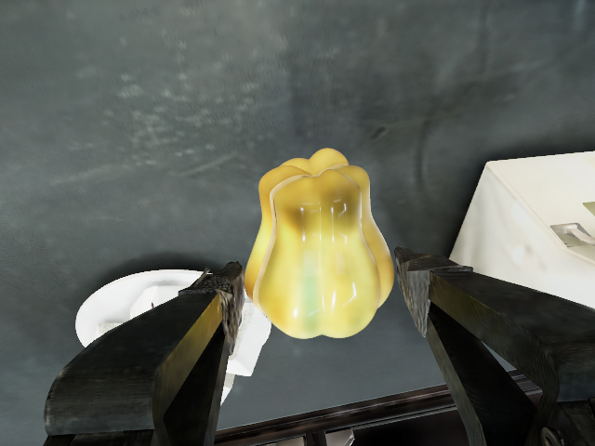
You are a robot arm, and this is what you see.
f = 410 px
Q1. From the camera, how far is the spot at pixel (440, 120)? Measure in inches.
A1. About 7.7in from the camera.

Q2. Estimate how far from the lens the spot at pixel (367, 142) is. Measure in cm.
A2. 20.0cm, roughly.

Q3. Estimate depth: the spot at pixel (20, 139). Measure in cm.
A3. The spot at pixel (20, 139) sits about 17.5cm away.

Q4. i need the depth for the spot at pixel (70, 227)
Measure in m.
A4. Maybe 0.212m.

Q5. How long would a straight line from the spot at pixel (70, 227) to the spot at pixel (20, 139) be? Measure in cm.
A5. approx 5.3cm

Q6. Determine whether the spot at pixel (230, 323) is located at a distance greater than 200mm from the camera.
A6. no

